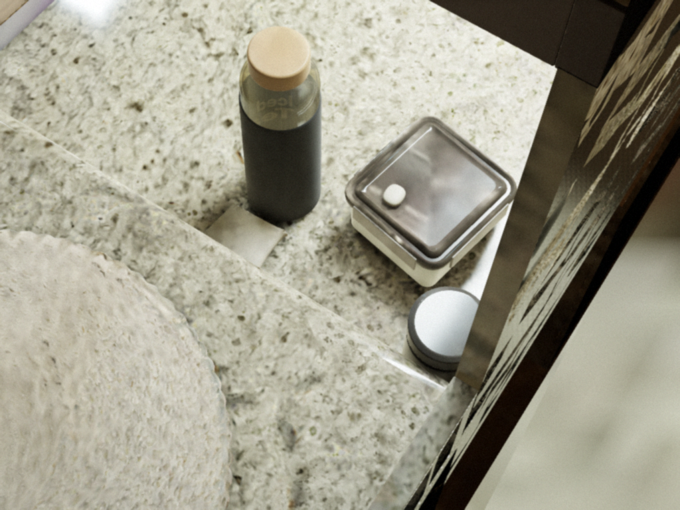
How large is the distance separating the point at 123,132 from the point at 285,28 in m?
0.281

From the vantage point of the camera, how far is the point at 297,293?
1035mm

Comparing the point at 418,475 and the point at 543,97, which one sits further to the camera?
the point at 543,97

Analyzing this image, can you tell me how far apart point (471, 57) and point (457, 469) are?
877mm

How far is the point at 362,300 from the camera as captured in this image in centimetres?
115.6

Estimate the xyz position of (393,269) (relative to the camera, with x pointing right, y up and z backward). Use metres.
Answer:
(0.050, -0.014, -1.171)

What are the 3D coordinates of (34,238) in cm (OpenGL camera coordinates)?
(-25.1, 1.3, -104.0)

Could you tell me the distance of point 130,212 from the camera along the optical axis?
1.058m

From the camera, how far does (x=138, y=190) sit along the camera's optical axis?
1199mm

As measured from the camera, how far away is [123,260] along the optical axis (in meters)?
1.039

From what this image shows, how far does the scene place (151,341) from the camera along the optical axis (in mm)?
1003

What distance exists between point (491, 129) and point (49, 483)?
55.3 cm

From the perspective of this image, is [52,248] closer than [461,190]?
Yes

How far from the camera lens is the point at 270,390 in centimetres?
99.3

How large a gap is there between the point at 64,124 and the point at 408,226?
1.191 ft

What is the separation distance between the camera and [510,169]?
1221 mm

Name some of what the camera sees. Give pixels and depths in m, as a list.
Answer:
- food container [441, 207]: 1.122 m

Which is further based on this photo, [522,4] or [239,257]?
[239,257]
